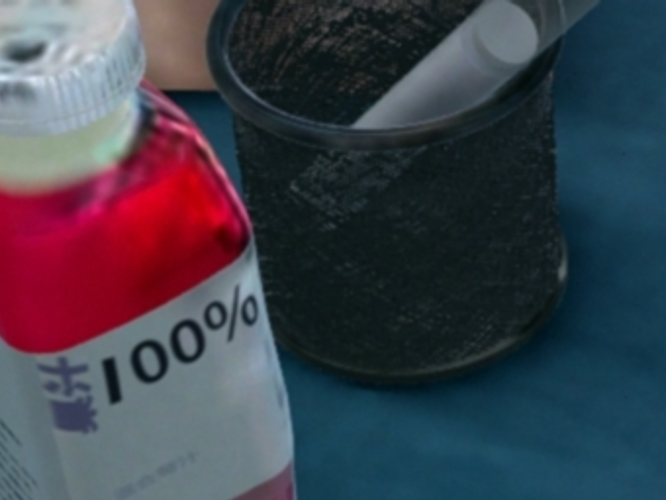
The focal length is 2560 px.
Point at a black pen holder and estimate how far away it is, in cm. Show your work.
Location: (459, 308)
Edge pixels: (243, 192), (556, 189)
Size in pixels = √((556 − 243)² + (192 − 189)²) = 313 px
Real size ≈ 8.1 cm
Depth = focal length × real size / size in pixels = 2560 × 8.1 / 313 = 66.2 cm
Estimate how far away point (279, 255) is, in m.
0.66
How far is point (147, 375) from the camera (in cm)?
51.0
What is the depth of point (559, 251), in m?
0.69
